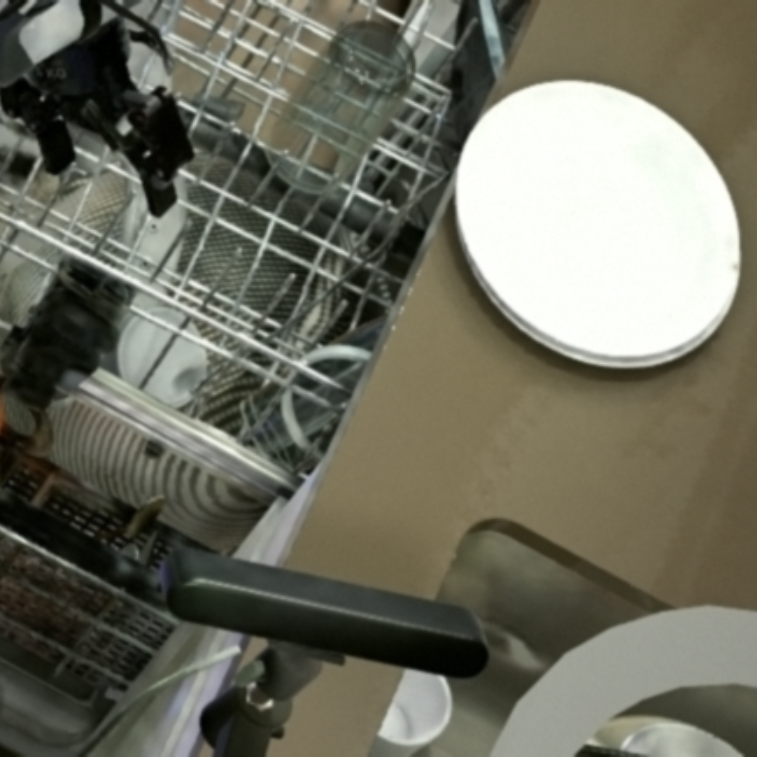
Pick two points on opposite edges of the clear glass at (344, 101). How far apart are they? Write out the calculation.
Real size ~ 13.6 cm
Edges: (290, 183), (392, 30)
Size in the image = sqrt((392 - 290)**2 + (183 - 30)**2) = 184 px
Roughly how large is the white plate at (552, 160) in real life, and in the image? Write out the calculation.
Real size ~ 20.0 cm
Edges: (489, 111), (706, 328)
Size in the image = sqrt((706 - 489)**2 + (328 - 111)**2) = 307 px
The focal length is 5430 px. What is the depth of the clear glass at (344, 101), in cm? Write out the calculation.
Depth = focal length * real size / size in the image = 5430 * 13.6 / 184 = 401.3 cm
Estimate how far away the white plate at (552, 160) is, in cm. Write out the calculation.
Depth = focal length * real size / size in the image = 5430 * 20.0 / 307 = 353.7 cm
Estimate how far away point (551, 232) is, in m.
3.534
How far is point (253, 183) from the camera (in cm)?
407.6
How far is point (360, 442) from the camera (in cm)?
343.4
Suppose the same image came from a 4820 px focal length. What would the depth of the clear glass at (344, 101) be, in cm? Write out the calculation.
Depth = focal length * real size / size in the image = 4820 * 13.6 / 184 = 356.3 cm
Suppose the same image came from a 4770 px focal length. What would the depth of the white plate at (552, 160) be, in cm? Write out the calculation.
Depth = focal length * real size / size in the image = 4770 * 20.0 / 307 = 310.7 cm
